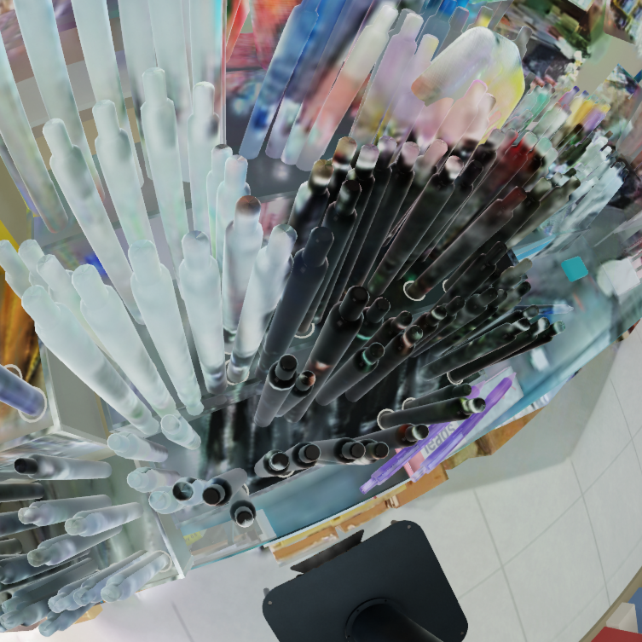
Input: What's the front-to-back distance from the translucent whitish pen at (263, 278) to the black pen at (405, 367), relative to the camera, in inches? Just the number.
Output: 5.6
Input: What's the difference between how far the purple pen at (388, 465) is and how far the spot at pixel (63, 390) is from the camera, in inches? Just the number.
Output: 5.2
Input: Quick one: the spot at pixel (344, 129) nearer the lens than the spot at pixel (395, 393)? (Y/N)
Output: Y.
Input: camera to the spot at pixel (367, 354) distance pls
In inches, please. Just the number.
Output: 5.4
